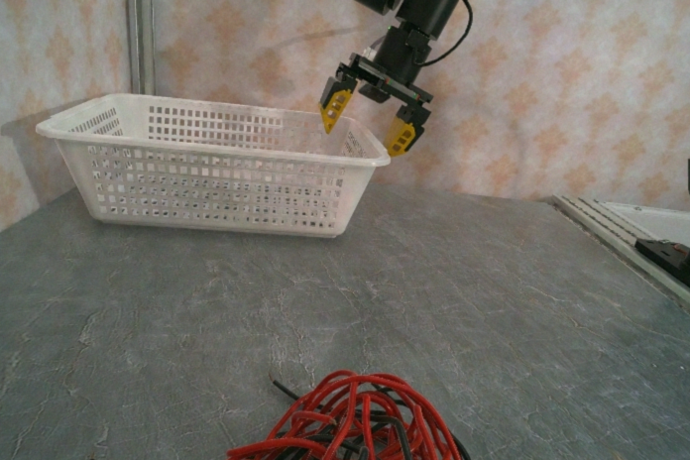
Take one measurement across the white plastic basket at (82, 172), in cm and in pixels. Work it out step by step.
True size ≈ 30.1 cm
Opposite edges: (62, 154), (371, 175)
Apparent size = sqrt((371 - 62)^2 + (175 - 154)^2) = 310 px
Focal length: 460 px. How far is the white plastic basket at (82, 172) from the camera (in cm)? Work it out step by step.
Depth = focal length * true size / apparent size = 460 * 30.1 / 310 = 44.7 cm
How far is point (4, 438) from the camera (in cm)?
24.6
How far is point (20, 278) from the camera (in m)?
0.385
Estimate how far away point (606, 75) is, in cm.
76.6
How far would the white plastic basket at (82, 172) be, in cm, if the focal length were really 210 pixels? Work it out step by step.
Depth = focal length * true size / apparent size = 210 * 30.1 / 310 = 20.4 cm
